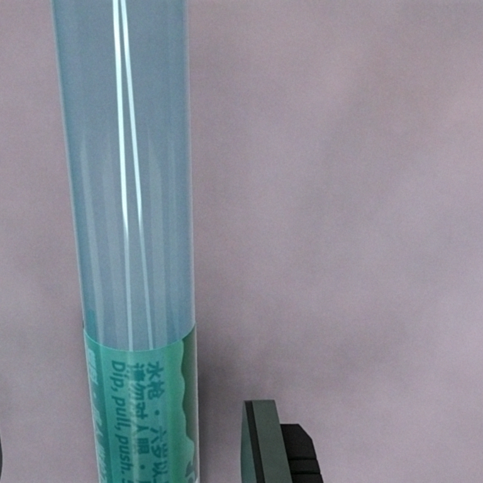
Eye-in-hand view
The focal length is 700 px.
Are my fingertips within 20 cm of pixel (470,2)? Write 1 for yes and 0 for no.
1
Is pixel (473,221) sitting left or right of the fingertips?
Right.
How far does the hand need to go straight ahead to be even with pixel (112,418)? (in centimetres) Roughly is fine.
Approximately 1 cm.
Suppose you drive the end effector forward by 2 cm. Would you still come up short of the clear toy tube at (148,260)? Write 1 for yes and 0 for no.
0
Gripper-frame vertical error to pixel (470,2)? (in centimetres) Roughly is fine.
Up: 9 cm.
